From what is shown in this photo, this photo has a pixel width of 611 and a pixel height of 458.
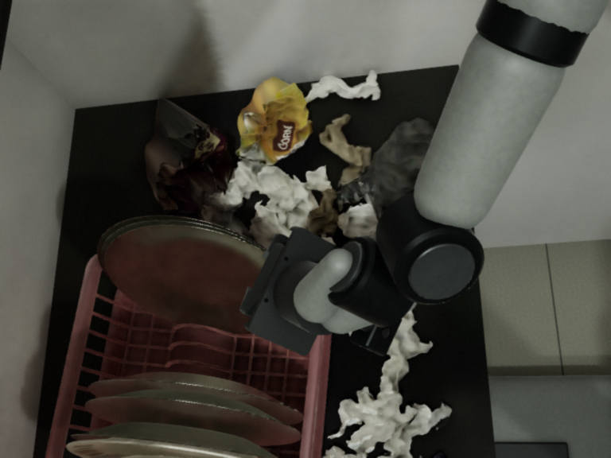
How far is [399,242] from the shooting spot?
47.2 centimetres

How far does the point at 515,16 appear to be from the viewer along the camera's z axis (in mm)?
397

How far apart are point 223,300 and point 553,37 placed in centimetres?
59.1

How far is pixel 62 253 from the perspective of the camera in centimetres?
103.4

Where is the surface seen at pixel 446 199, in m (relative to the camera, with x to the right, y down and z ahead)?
(0.091, -0.019, 0.453)

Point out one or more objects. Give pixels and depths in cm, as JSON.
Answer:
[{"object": "plate", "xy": [203, 436], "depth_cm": 69.0}, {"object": "yellow snack wrapper", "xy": [271, 130], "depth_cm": 101.3}, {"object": "dark snack wrapper", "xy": [205, 150], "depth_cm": 95.6}, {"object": "pink plastic dish rack", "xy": [60, 411], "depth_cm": 82.6}, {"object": "tissue", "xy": [394, 366], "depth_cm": 86.3}]

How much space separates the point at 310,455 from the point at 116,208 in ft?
1.60

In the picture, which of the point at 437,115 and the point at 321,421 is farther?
the point at 437,115

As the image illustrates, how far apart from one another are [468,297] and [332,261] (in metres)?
0.43

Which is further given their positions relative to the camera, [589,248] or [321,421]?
[589,248]

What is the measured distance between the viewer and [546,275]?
1.73 metres

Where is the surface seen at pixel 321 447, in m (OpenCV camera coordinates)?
(0.019, 0.265, 0.848)

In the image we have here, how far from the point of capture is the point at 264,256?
2.263ft

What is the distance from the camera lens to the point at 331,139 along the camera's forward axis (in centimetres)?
98.7

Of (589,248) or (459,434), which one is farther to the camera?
(589,248)

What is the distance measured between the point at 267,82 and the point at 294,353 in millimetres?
398

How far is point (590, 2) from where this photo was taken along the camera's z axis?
1.269 ft

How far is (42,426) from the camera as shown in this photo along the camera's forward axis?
0.95 metres
